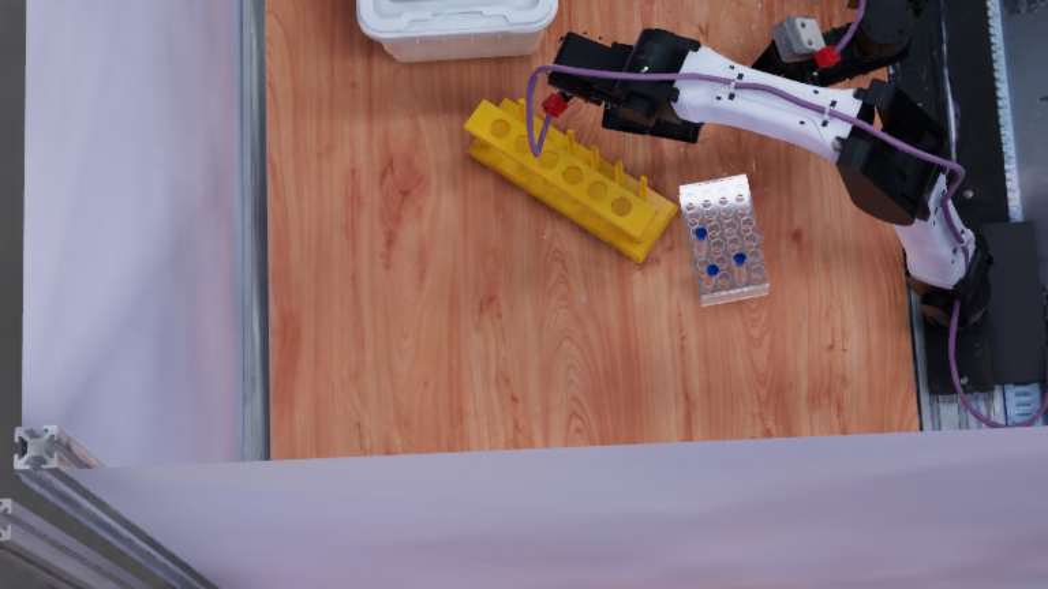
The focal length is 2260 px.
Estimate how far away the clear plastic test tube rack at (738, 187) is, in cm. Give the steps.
Real size ≈ 13.6 cm
Edges: (711, 180), (736, 299)
Size in the image = √((736 − 711)² + (299 − 180)²) = 122 px
Distance from the camera = focal length × real size / size in the image = 2260 × 13.6 / 122 = 251.9 cm
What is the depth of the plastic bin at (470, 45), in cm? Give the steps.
Real size ≈ 17.4 cm
Edges: (383, 47), (538, 43)
Size in the image = √((538 − 383)² + (47 − 43)²) = 155 px
Distance from the camera = focal length × real size / size in the image = 2260 × 17.4 / 155 = 253.7 cm
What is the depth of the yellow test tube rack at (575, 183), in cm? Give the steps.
Real size ≈ 24.9 cm
Edges: (473, 111), (661, 232)
Size in the image = √((661 − 473)² + (232 − 111)²) = 224 px
Distance from the camera = focal length × real size / size in the image = 2260 × 24.9 / 224 = 251.2 cm
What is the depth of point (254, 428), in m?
2.519
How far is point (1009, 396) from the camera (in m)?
2.459
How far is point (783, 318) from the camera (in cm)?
249.6
